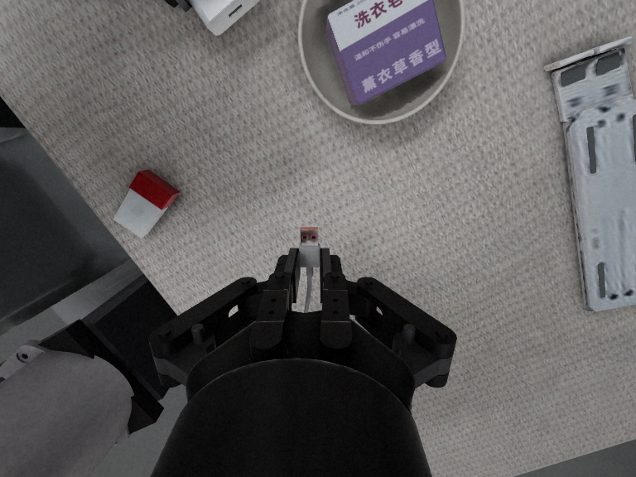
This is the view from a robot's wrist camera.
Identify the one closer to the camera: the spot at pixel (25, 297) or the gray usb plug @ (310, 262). It looks like the gray usb plug @ (310, 262) is nearer.
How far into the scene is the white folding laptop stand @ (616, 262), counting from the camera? Its depth is about 31.5cm.
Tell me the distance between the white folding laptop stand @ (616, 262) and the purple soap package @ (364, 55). roughly 34.5cm
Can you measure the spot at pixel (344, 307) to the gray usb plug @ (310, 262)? Somewhere around 7.7cm.
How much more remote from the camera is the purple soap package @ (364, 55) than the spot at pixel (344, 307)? Around 7.9cm deeper.
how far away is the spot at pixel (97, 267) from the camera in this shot Roughly 51.0cm.
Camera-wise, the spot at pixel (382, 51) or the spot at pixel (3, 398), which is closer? The spot at pixel (382, 51) is closer to the camera.
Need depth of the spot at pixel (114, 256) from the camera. Looks like 52.5cm.
